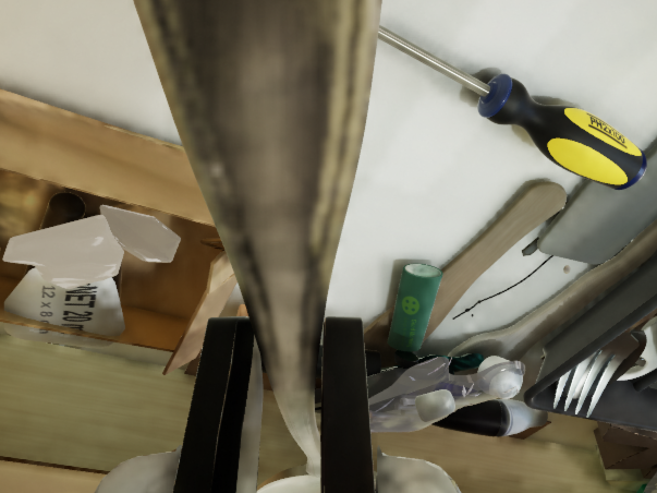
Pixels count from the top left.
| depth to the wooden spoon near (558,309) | 433mm. |
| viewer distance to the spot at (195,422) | 87mm. |
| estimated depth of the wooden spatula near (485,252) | 388mm. |
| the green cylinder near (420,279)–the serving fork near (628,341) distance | 178mm. |
